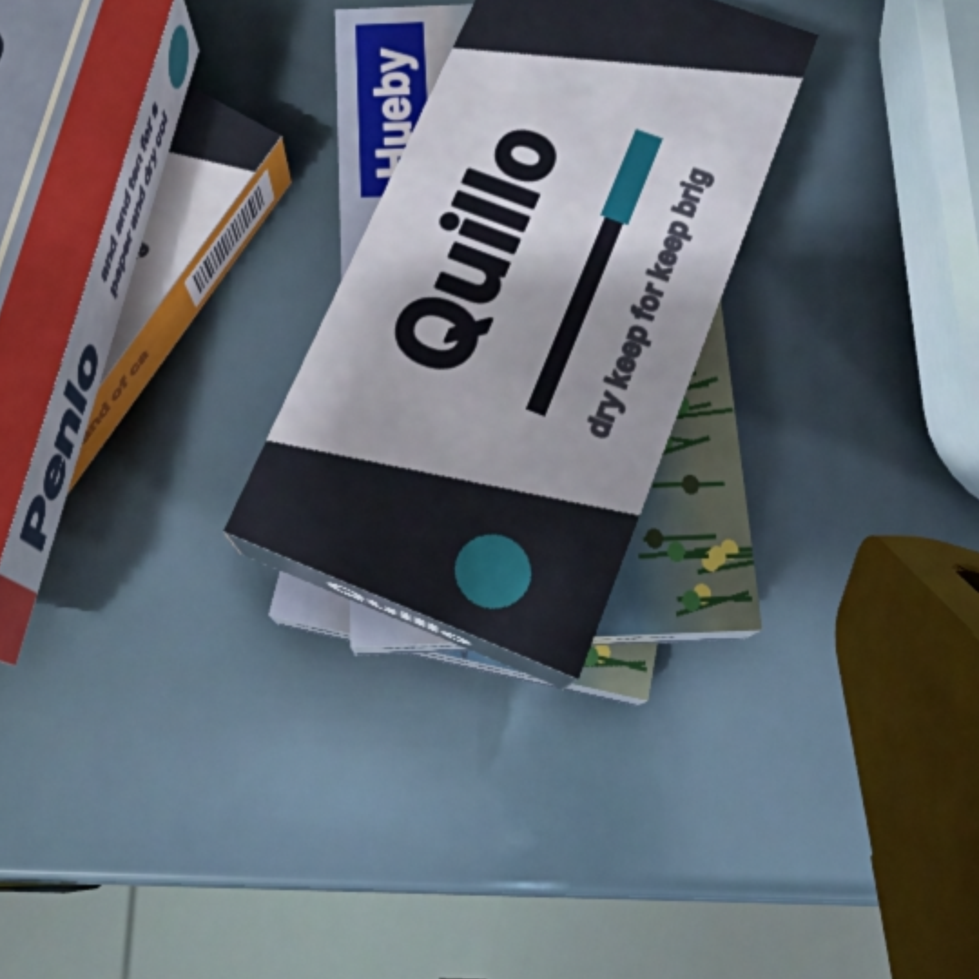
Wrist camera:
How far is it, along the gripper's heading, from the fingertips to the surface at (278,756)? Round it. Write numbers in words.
three inches
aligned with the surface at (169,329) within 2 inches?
no
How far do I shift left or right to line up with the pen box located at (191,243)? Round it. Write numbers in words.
left by two inches
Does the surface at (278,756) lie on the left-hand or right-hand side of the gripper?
left
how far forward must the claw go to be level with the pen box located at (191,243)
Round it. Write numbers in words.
six inches
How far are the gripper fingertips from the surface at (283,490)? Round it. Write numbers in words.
five inches
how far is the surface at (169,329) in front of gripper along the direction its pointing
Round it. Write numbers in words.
six inches
